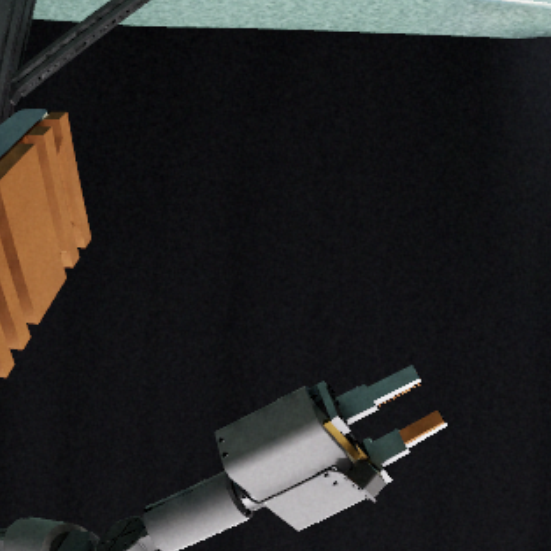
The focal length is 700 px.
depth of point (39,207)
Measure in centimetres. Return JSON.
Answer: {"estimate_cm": 6.8}
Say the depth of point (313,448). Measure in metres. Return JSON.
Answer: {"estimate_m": 0.527}
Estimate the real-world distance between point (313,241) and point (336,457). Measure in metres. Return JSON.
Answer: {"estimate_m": 1.049}
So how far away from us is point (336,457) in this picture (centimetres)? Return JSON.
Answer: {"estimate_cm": 54.3}
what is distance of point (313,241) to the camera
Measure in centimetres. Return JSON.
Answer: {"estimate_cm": 156.8}
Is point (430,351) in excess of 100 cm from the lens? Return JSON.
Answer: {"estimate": true}
